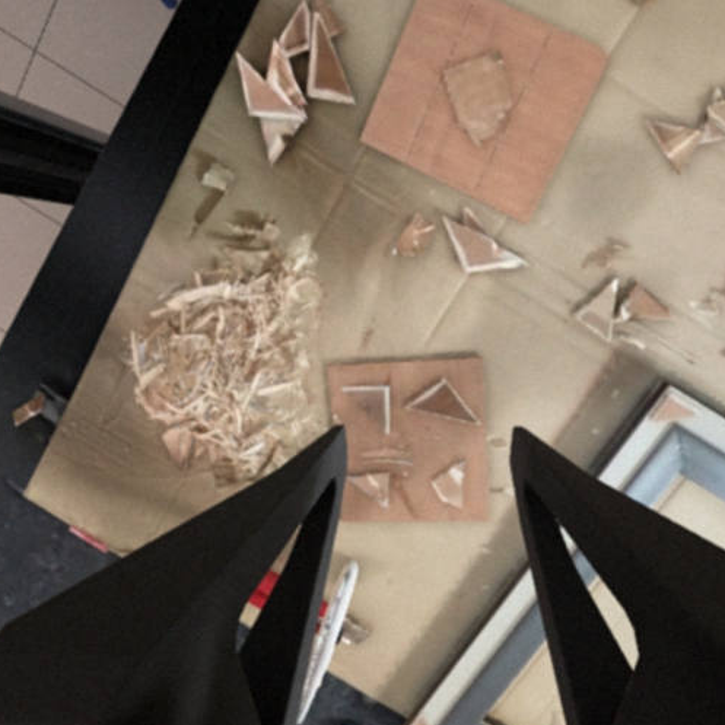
is the square wooden board at x=530, y=124 thinner than 2.8 cm across
=> no
